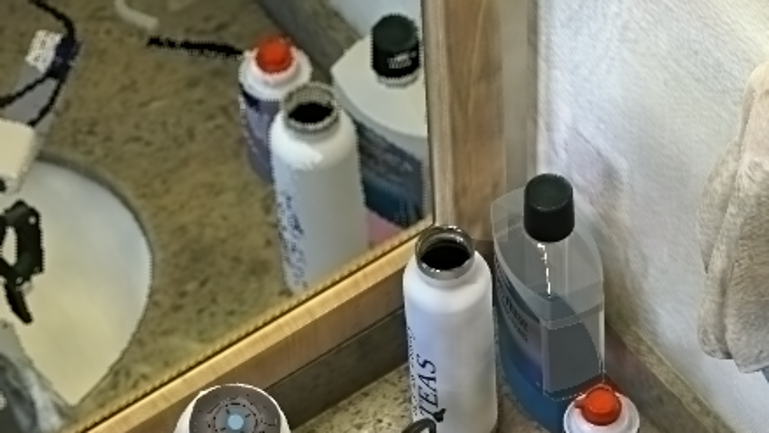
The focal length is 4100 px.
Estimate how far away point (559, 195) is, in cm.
341.4
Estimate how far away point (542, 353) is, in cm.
351.2
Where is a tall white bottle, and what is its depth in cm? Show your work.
Pixel: (454, 309)
Opposite edges: (408, 342), (493, 338)
Span in the image = √((493 - 408)² + (342 - 338)²) = 85 px
Physical span ≈ 7.3 cm
Distance = focal length × physical span / span in the image = 4100 × 7.3 / 85 = 352.1 cm
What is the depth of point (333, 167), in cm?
339.4
